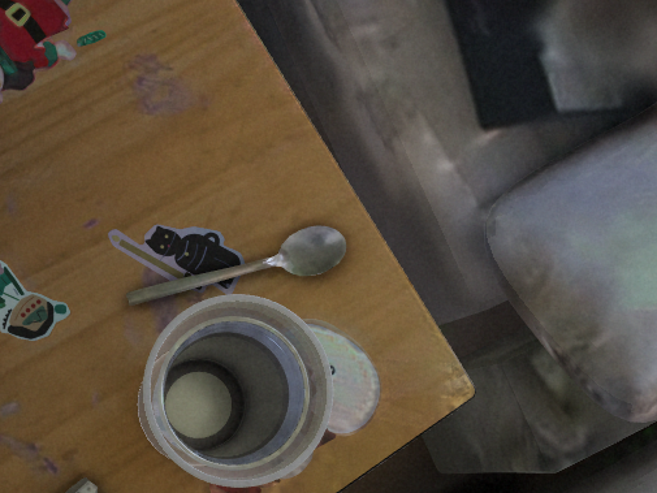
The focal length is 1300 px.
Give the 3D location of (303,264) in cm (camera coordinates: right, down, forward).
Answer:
(-1.8, 1.4, 96.5)

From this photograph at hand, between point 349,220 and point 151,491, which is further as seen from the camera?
point 349,220

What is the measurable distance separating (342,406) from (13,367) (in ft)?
0.765

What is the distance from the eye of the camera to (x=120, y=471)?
905mm

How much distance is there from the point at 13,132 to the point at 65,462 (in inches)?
9.13

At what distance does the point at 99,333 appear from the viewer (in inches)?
36.16

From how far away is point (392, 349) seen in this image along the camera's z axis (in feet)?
3.201

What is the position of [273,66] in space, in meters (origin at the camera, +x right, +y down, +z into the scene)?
(-0.041, -0.135, 0.989)

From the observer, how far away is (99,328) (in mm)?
919

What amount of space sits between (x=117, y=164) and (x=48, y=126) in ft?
0.176

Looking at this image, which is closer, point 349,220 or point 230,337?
point 230,337

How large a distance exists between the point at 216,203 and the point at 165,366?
19.0 centimetres

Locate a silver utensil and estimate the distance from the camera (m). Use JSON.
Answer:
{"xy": [292, 256], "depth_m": 0.966}

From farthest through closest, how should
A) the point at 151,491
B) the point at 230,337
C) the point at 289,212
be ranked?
the point at 289,212 → the point at 151,491 → the point at 230,337

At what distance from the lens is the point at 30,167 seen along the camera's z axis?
3.038ft

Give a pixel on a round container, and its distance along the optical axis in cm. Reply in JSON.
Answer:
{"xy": [256, 377], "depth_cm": 89.8}

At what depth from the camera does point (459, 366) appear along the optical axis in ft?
3.242

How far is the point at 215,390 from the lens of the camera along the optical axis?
92.9 centimetres

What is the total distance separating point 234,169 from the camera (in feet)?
3.171
